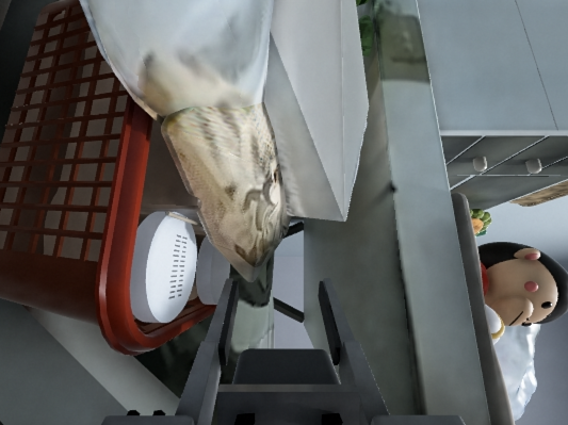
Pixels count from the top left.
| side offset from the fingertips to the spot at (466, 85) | Right by 0.143 metres. |
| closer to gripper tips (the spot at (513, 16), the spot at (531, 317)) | The spot at (531, 317). |
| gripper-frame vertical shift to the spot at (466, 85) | Up by 0.114 metres. |
